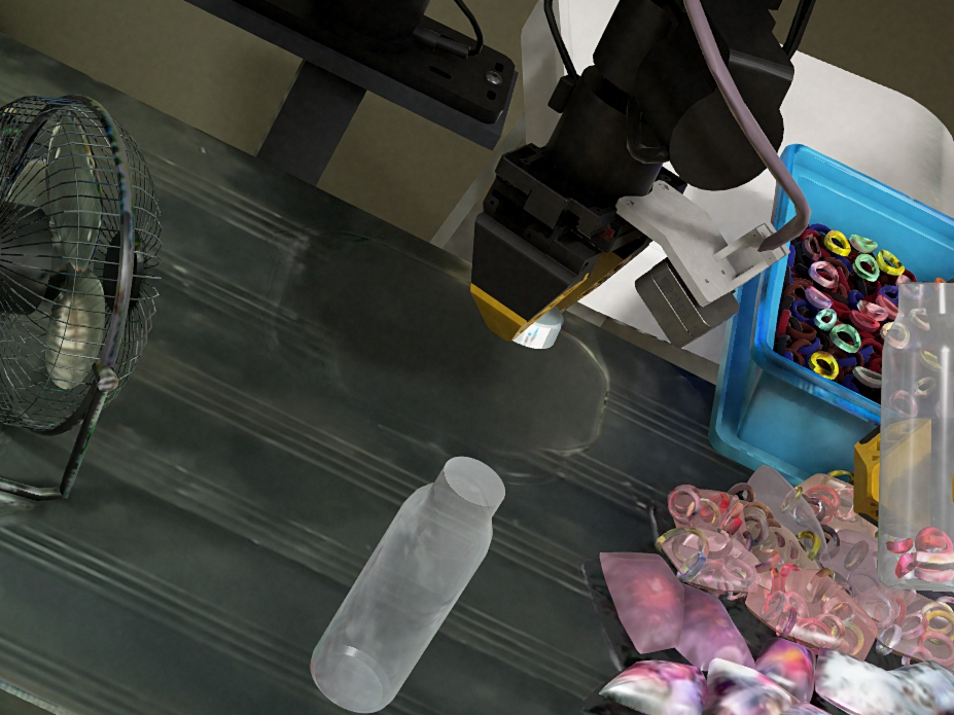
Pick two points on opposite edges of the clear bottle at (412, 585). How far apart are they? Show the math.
Actual span: about 4.5 cm
Edges: (369, 558), (450, 609)
Span in pixels = sqrt((450 - 369)^2 + (609 - 558)^2) = 96 px
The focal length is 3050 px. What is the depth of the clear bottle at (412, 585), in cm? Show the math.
Depth = focal length * actual span / span in pixels = 3050 * 4.5 / 96 = 143.0 cm
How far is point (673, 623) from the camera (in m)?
1.587
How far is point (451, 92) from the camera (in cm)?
185.7
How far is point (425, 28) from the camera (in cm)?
189.9
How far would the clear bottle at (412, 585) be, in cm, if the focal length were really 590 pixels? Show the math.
Depth = focal length * actual span / span in pixels = 590 * 4.5 / 96 = 27.7 cm
